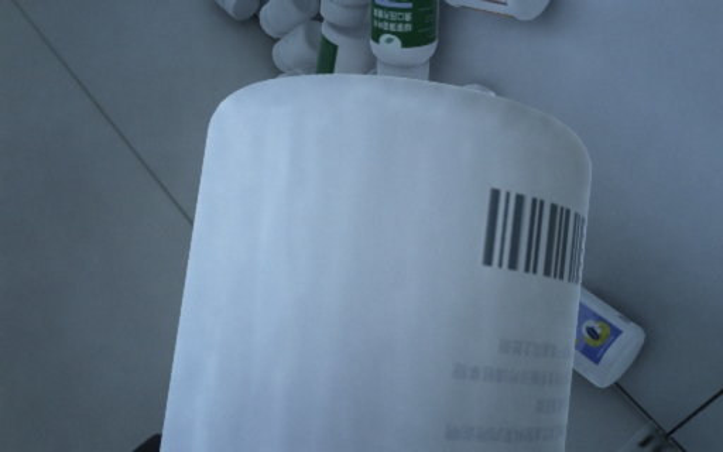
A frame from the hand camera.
Seen from the camera, the spot at 662,0 lies at a depth of 445mm.
For the spot at 634,448 versus the spot at 312,322, the deeper object is the spot at 634,448.
Of the spot at 332,109 and the spot at 82,6, the one nearer the lens is the spot at 332,109.
By my estimate, the spot at 2,50 is 637mm from the camera.
Measured from the camera, the spot at 336,50 is 603mm away.
